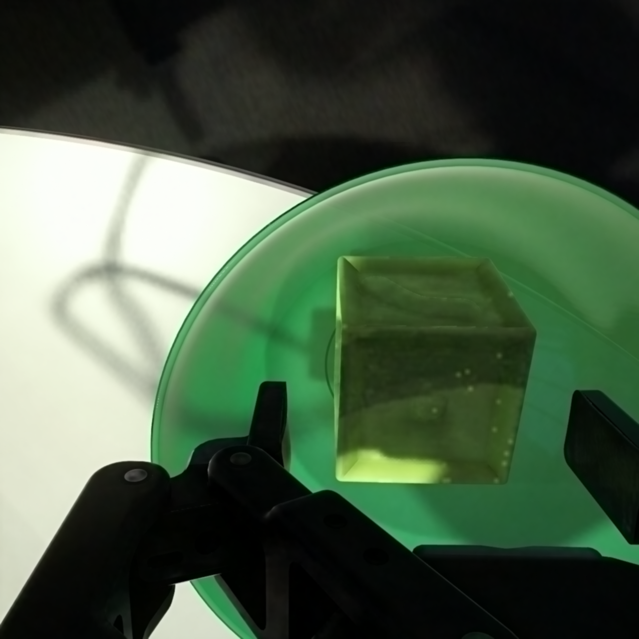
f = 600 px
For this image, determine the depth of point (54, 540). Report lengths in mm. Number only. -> 90
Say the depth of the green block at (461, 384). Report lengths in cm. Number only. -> 17.2
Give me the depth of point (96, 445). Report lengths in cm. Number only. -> 24.0
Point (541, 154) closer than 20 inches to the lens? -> No.
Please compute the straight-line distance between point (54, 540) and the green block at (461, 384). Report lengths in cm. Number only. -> 11.6
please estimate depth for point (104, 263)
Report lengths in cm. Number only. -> 22.3
